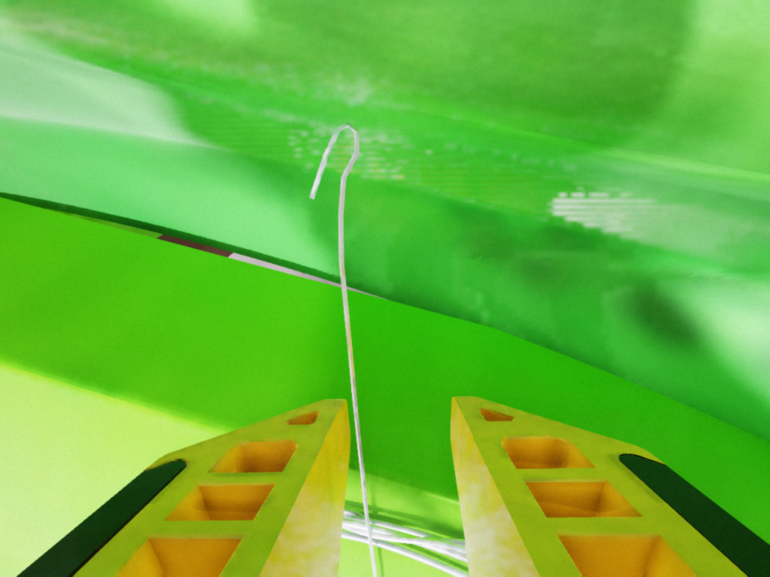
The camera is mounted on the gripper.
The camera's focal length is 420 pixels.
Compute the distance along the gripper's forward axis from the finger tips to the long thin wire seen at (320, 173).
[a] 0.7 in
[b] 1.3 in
[a] 0.7 in

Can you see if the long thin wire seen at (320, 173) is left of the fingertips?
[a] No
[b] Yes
[b] Yes

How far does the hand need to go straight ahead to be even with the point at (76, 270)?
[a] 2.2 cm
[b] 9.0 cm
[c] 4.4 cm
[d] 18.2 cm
[b] 9.0 cm

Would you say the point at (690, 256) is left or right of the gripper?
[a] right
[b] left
[a] right

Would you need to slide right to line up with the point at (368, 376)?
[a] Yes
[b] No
[b] No

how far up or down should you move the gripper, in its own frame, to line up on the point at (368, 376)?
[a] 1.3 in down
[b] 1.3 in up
[a] 1.3 in down

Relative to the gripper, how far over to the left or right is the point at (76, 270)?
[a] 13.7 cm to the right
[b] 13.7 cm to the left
[b] 13.7 cm to the left

